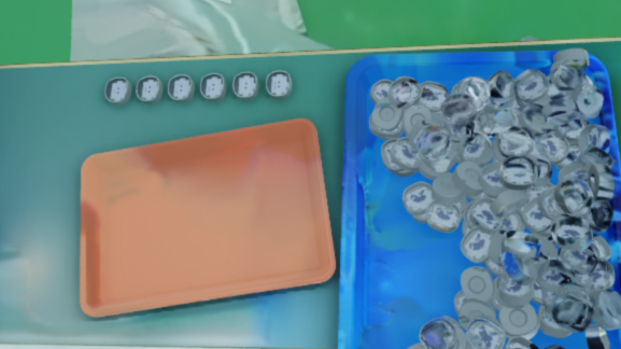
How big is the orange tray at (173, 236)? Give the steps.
True size ≈ 24.0 cm
Edge pixels: (80, 235), (325, 198)
Apparent size = √((325 - 80)² + (235 - 198)²) = 248 px
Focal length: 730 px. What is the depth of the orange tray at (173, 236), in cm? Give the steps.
Depth = focal length · true size / apparent size = 730 · 24.0 / 248 = 70.6 cm
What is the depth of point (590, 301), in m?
0.582
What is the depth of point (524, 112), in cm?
66.0
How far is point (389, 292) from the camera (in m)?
0.653
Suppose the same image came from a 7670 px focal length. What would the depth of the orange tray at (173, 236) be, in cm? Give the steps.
Depth = focal length · true size / apparent size = 7670 · 24.0 / 248 = 742.3 cm
